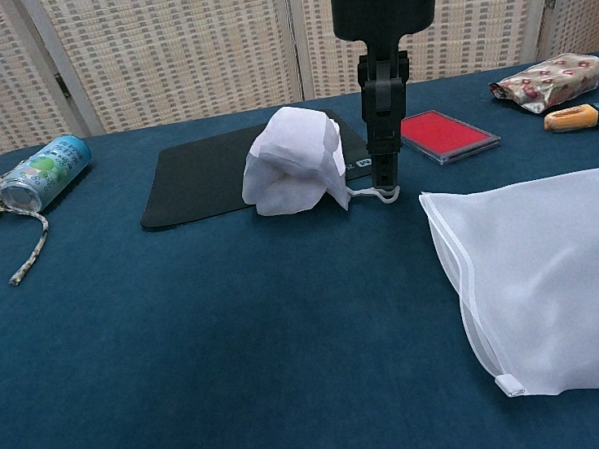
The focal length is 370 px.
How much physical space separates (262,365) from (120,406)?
0.315 ft

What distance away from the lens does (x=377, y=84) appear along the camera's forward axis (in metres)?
0.247

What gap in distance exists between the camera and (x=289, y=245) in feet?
1.139

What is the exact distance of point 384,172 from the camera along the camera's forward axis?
313 mm

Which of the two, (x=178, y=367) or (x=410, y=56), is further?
(x=410, y=56)

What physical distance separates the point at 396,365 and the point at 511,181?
24.4cm

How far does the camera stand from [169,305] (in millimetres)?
309

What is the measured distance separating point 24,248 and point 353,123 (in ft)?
1.502

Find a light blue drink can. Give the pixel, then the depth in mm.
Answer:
(63, 158), 528 mm

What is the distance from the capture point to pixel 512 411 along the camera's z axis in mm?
199

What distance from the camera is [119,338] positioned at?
0.289 meters

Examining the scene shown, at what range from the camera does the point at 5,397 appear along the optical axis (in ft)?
0.862

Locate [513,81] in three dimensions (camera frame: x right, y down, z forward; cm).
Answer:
(29.5, -19.6, 50.7)

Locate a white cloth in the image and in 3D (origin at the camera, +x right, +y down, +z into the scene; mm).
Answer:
(290, 157), at (-8, -62, 344)

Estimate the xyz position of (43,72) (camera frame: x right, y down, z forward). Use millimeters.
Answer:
(-482, -285, 693)

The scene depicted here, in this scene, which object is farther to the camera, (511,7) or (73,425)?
(511,7)

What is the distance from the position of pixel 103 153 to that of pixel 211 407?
1.812ft

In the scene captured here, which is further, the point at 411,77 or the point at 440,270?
the point at 411,77

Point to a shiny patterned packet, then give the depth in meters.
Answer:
(582, 78), 0.473 meters

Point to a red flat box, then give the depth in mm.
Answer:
[433,129], 477 mm

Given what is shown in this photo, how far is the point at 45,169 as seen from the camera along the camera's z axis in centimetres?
49.2
